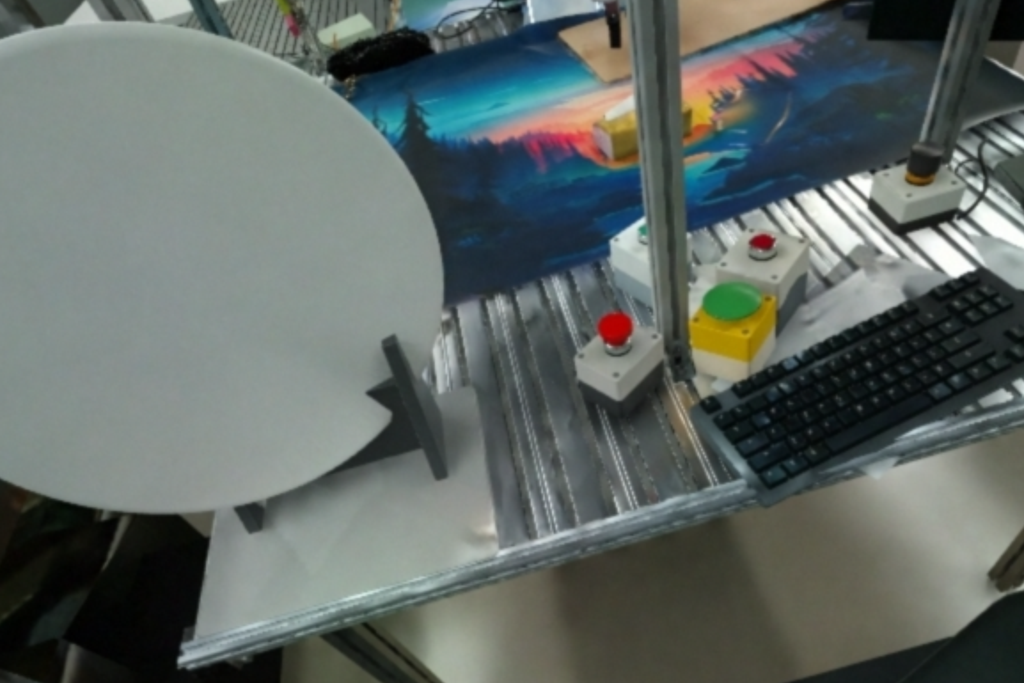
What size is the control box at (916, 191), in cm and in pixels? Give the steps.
True span ≈ 8.6 cm
Edges: (898, 166), (940, 223)
Span in the image = √((940 − 898)² + (223 − 166)²) = 71 px
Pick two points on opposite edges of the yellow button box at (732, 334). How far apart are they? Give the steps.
True span ≈ 10.2 cm
Edges: (732, 282), (732, 381)
Span in the image = 381 − 282 = 99 px
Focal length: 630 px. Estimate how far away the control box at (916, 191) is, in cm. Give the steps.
Depth = focal length × true span ÷ span in the image = 630 × 8.6 ÷ 71 = 76.3 cm
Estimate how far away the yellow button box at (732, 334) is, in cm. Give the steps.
Depth = focal length × true span ÷ span in the image = 630 × 10.2 ÷ 99 = 64.9 cm
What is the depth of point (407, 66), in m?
1.350
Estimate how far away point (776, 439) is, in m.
0.589
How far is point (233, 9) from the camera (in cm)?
212.7
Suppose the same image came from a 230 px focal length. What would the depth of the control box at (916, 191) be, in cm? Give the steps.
Depth = focal length × true span ÷ span in the image = 230 × 8.6 ÷ 71 = 27.9 cm
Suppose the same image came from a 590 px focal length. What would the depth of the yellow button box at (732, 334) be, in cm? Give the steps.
Depth = focal length × true span ÷ span in the image = 590 × 10.2 ÷ 99 = 60.8 cm
